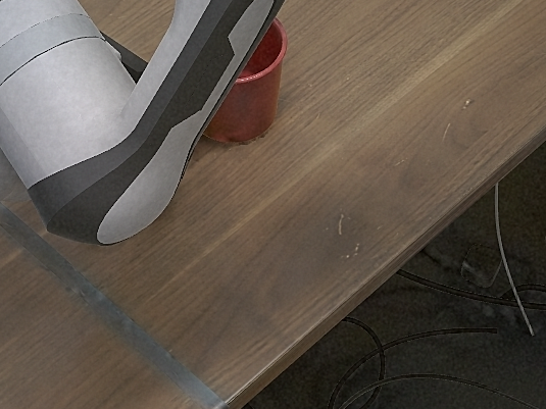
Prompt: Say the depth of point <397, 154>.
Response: 4.4 feet.

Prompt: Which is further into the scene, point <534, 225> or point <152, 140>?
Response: Point <534, 225>.

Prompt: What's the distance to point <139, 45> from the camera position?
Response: 4.6 feet.

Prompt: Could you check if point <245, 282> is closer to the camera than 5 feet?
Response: Yes.

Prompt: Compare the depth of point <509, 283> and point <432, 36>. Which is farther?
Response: Point <509, 283>.

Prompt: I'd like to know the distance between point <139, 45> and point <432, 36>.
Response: 0.9 feet.

